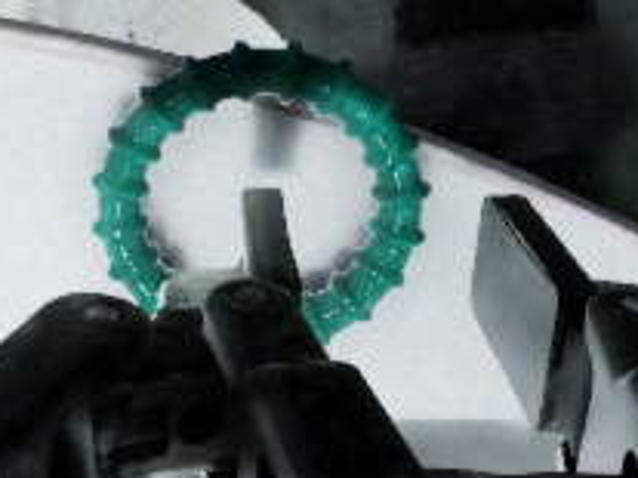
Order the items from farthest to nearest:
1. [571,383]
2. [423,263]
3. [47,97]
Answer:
1. [423,263]
2. [47,97]
3. [571,383]

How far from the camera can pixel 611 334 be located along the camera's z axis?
0.416 ft

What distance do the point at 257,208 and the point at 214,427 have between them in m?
0.043

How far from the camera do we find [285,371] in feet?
0.343

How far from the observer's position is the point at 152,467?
0.406 feet

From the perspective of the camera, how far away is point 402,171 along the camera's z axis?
18.8cm

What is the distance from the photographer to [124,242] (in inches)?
7.37

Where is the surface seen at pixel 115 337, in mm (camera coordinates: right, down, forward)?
(-23, 11, 116)

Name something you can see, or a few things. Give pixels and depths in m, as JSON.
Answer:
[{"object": "green ring", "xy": [226, 81], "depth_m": 0.177}]

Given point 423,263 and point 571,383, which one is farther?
point 423,263

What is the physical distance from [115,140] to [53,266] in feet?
0.113

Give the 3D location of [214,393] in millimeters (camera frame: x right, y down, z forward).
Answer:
(-13, 18, 123)

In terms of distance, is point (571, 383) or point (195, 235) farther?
point (195, 235)

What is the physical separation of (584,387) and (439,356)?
0.264 ft

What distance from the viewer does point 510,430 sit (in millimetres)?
227

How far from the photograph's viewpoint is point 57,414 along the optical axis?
0.346 feet

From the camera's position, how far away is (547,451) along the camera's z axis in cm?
23.1

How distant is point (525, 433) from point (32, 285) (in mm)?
109
